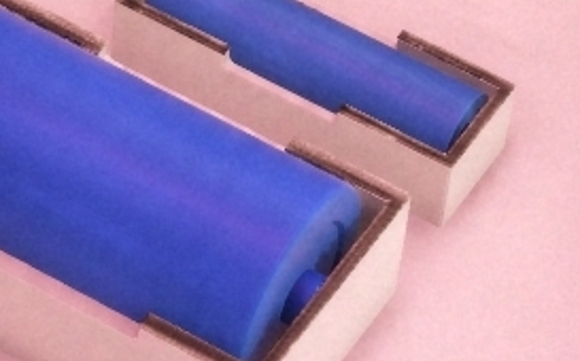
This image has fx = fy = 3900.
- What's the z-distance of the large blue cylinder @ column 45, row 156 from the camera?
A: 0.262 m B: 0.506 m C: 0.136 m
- B
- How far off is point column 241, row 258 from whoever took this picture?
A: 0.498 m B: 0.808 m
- A
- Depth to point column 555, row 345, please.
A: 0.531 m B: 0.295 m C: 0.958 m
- A
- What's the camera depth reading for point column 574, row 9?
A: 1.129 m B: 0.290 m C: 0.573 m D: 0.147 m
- C
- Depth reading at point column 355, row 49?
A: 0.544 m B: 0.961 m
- A
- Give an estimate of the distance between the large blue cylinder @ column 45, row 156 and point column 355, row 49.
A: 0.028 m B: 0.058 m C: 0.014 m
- B
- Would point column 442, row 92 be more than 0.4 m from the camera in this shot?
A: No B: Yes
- B
